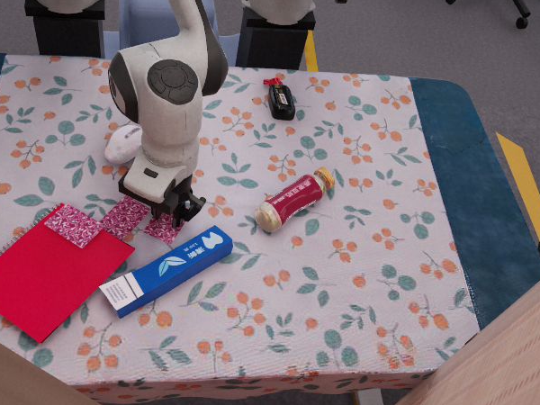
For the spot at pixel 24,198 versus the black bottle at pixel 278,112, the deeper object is the black bottle at pixel 278,112.
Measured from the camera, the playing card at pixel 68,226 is 102.5 centimetres away.
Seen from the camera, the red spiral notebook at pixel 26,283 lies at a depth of 95.4 centimetres.
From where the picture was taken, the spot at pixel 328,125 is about 129.4 centimetres away.
